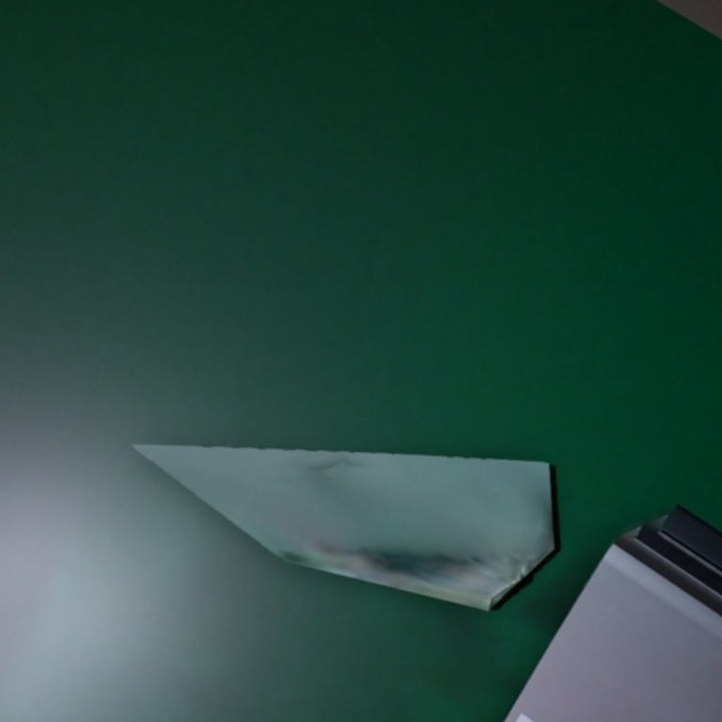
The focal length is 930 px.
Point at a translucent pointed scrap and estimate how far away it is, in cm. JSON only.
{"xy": [386, 517], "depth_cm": 22.3}
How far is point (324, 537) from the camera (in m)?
0.22
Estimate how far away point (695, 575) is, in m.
0.18
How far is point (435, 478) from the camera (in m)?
0.23
